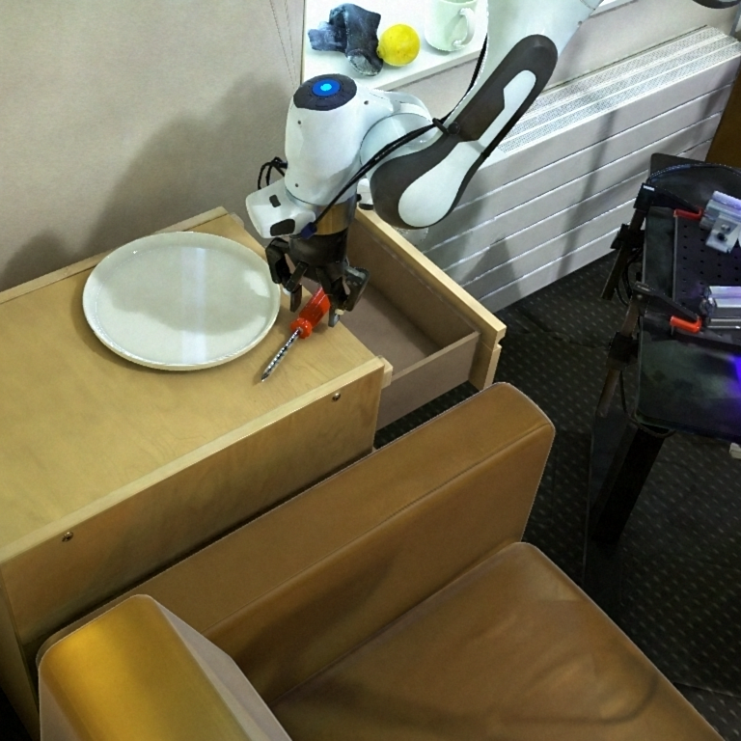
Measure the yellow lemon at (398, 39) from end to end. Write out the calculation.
Physical size: about 6.9 cm
Edges: (398, 23), (398, 65)
Apparent size = 65 - 23 = 42 px
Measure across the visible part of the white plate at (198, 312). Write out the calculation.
Physical size: about 26.3 cm
Edges: (83, 301), (280, 301)
Apparent size = 280 - 83 = 197 px
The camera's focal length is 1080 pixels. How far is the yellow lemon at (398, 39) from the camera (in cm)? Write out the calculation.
Depth = focal length * physical size / apparent size = 1080 * 6.9 / 42 = 177.4 cm
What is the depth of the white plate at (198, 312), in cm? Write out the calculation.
Depth = focal length * physical size / apparent size = 1080 * 26.3 / 197 = 144.2 cm
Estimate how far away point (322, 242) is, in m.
1.31
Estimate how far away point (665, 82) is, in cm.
220.6
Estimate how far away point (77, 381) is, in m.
1.36
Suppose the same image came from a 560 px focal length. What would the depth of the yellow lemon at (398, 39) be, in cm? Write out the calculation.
Depth = focal length * physical size / apparent size = 560 * 6.9 / 42 = 92.0 cm
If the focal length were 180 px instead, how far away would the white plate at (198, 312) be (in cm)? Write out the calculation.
Depth = focal length * physical size / apparent size = 180 * 26.3 / 197 = 24.0 cm
